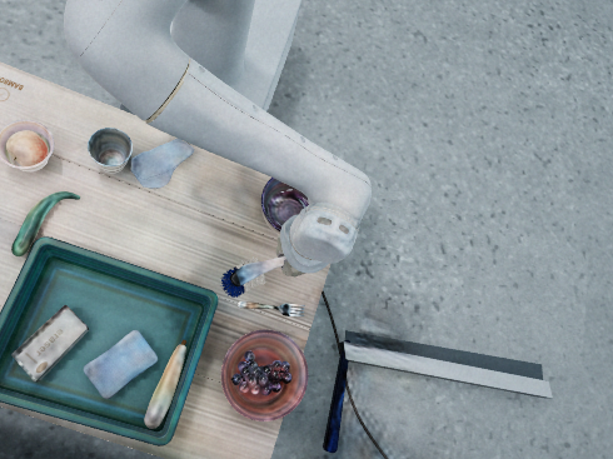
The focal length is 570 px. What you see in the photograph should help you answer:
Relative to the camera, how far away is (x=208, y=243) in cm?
112.5

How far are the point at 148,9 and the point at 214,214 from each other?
0.609 m

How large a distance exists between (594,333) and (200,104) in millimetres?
1674

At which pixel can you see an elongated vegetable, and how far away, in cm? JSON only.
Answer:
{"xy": [173, 374], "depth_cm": 100.8}

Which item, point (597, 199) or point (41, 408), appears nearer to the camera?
point (41, 408)

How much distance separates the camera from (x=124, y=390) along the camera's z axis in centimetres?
100.6

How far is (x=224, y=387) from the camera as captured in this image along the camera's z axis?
3.313 feet

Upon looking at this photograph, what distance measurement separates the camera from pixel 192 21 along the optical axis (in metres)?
1.142

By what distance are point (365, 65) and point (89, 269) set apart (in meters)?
1.221

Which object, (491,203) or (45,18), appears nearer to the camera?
(45,18)

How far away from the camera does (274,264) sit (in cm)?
100.3

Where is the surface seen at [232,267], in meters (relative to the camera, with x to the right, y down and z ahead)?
(-0.147, 0.074, 1.124)

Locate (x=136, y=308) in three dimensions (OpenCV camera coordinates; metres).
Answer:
(-0.312, 0.145, 1.051)

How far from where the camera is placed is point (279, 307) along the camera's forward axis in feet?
3.670

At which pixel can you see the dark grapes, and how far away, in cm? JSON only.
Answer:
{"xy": [252, 378], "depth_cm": 102.9}

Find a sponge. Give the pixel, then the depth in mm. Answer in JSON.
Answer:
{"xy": [134, 347], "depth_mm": 1006}

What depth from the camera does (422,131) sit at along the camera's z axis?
6.194 feet

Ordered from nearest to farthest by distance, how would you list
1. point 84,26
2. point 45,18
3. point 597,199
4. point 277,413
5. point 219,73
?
1. point 84,26
2. point 277,413
3. point 219,73
4. point 45,18
5. point 597,199

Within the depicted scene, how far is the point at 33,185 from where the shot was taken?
106.8 cm

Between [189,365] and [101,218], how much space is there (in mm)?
334
